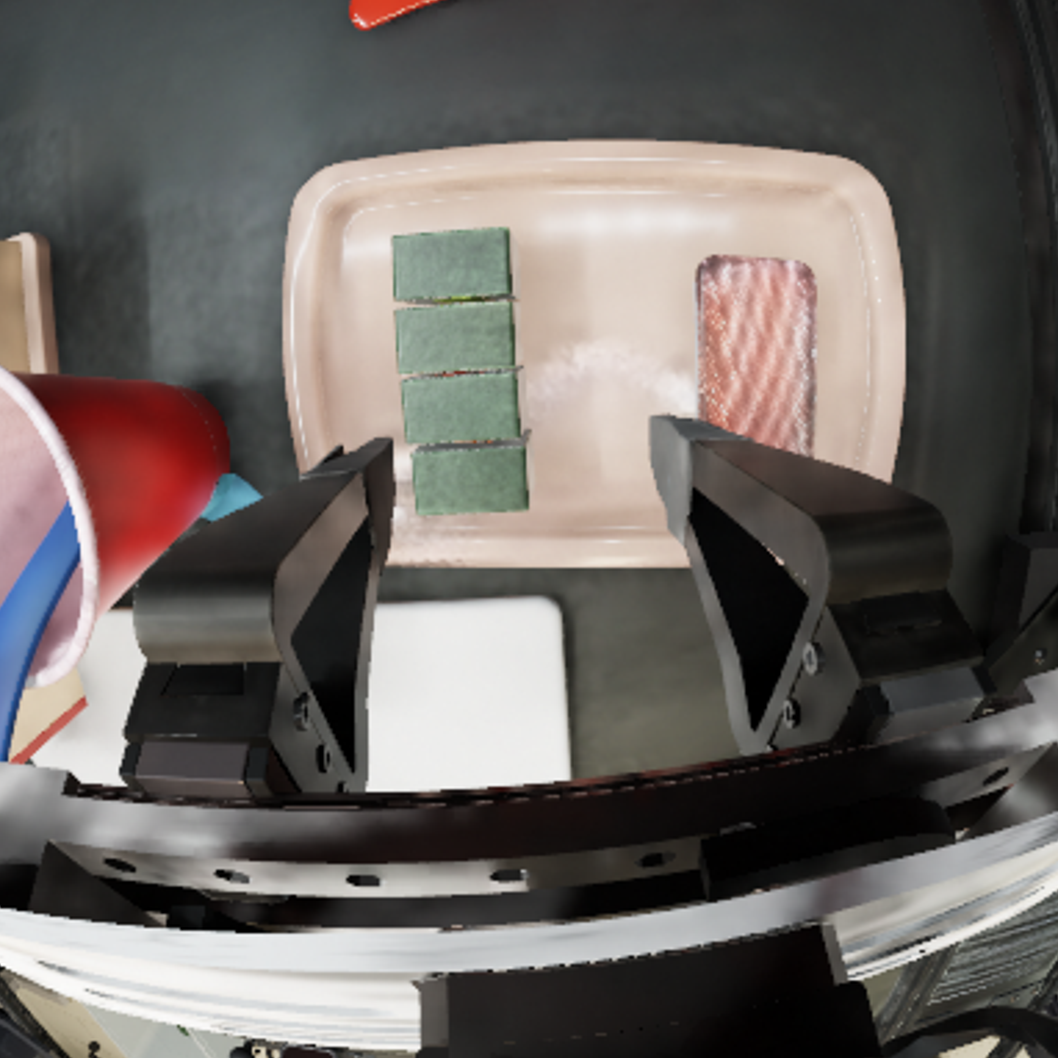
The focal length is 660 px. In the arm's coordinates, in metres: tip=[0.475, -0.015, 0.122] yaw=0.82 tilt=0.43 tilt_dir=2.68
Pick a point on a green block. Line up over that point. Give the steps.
Green block: at (463, 333)
Where the gripper would land: (538, 395)
Gap right in the image ≈ -0.018 m
Gap up in the image ≈ 0.024 m
Image right, in the arm's axes = (cos(yaw), sin(yaw)) = (cos(0.82), sin(0.82)) = (0.682, 0.731)
Image up, in the arm's axes = (-sin(yaw), cos(yaw)) = (-0.731, 0.682)
Move = gap right · image right + gap up · image up = -0.018 · (0.682, 0.731) + 0.024 · (-0.731, 0.682) = (-0.030, 0.003) m
Target = tip + move = (0.475, -0.015) + (-0.030, 0.003) = (0.445, -0.012) m
Length of the move = √((-0.030)² + 0.003²) = 0.030 m
Lined up already (within 0.02 m)? 0.030 ≥ 0.02, so no
